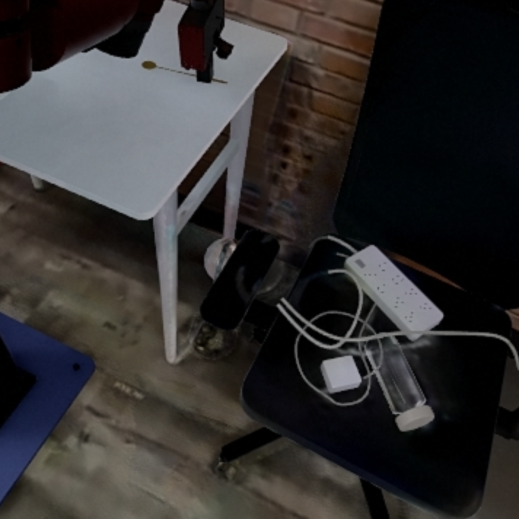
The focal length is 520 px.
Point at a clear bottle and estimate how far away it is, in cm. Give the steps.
Pixel: (392, 369)
Edges: (377, 379), (409, 364)
Apparent span = sqrt((409 - 377)^2 + (379 - 364)^2) = 35 px
True span ≈ 6.4 cm
Distance from the camera = focal length * true span / apparent span = 520 * 6.4 / 35 = 95.1 cm
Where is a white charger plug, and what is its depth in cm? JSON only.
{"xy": [341, 371], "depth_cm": 98.1}
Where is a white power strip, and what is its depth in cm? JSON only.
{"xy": [416, 308], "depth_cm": 108.6}
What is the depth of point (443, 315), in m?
1.11
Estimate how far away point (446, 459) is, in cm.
92.1
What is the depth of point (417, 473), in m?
0.90
